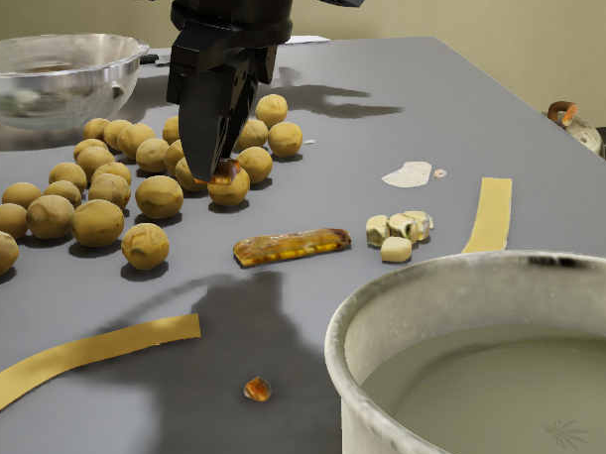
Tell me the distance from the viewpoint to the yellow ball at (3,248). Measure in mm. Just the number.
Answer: 598
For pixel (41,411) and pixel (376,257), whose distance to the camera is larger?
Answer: pixel (376,257)
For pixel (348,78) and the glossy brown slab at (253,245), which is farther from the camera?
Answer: pixel (348,78)
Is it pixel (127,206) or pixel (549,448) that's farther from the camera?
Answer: pixel (127,206)
